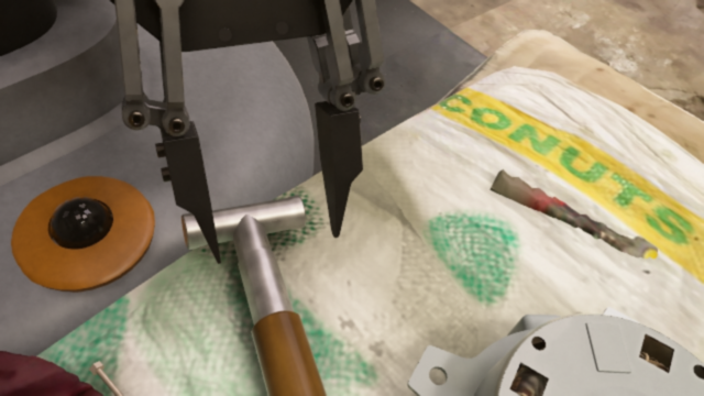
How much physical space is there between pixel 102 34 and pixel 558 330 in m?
0.380

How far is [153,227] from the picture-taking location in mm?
414

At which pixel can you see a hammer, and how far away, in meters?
(255,257), 0.291 meters

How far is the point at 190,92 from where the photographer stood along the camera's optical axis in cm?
49.5

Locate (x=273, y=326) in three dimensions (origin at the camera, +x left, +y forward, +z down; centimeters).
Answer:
(3.8, 26.8, 6.2)

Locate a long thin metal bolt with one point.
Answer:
(97, 366)

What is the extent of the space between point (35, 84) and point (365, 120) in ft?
1.709

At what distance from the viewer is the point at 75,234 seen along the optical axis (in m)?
0.385

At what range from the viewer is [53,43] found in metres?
0.403

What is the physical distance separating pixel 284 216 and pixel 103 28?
0.233 metres

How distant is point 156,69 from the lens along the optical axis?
0.502 meters

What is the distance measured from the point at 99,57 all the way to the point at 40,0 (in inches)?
2.09

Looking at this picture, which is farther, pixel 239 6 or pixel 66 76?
pixel 66 76

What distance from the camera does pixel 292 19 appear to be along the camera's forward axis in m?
0.195

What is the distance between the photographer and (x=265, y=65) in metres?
0.541

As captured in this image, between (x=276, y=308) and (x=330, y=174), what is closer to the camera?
(x=330, y=174)

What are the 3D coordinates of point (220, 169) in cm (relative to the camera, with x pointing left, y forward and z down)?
(10.8, 45.6, -2.3)

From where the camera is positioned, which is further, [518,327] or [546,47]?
[546,47]

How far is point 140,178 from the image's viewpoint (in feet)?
1.432
